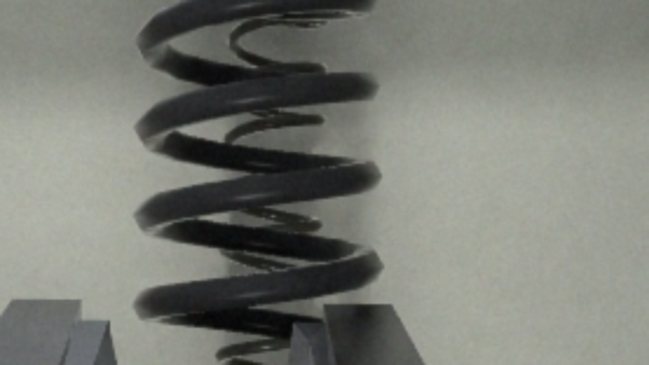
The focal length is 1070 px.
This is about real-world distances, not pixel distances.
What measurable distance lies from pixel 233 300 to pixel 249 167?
17 millimetres

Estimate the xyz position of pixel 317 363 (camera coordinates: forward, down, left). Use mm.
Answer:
(64, 11, 0)

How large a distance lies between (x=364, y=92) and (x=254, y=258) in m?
0.06

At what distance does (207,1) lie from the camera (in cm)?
6.4

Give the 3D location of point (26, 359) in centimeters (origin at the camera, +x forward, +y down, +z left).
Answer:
(5.9, 1.0, 1.7)

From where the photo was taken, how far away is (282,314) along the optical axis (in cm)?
7.7

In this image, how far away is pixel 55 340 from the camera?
0.06 m

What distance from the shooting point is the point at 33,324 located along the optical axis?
0.208 feet

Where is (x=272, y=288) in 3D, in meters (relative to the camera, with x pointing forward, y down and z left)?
(0.063, 0.006, 0.003)

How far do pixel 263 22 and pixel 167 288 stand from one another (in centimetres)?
5.8

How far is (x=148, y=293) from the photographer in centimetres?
6.7

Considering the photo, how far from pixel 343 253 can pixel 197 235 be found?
1.0cm

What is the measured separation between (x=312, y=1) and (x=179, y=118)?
0.01 m

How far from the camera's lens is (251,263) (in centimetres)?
12.4

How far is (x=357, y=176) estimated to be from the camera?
6.6 centimetres

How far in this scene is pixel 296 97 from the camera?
64 mm

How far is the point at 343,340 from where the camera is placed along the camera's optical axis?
6.4 centimetres
